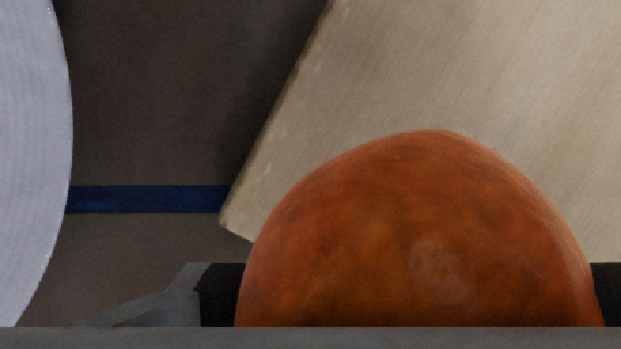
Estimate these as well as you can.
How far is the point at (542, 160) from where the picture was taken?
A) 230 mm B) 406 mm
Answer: A) 230 mm
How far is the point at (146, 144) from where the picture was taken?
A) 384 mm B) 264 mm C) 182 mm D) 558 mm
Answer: B) 264 mm
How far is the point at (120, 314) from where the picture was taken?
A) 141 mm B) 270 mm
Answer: A) 141 mm
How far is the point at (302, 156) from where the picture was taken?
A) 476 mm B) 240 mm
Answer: B) 240 mm
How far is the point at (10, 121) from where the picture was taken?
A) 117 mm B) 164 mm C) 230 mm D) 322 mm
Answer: C) 230 mm
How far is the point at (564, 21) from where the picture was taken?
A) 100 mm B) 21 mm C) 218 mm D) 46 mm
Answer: C) 218 mm
